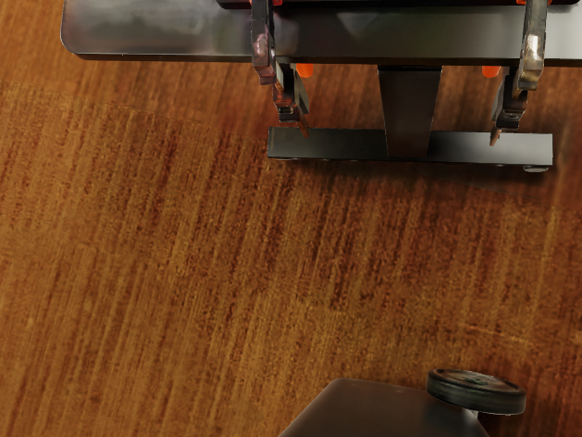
Estimate the camera's range to point (564, 252). [meters] Reply in plain English. Depth: 1.15 m.
Depth check: is point (424, 380) in front of the clamp seen at (504, 106) from the camera's point of view? True or false? False.
I want to know how far point (439, 413) is from the camera. [meters] Reply in plain English. I'd say 0.98 m.
Is the gap between the camera and point (195, 148) smaller than 1 m? True or false? False.
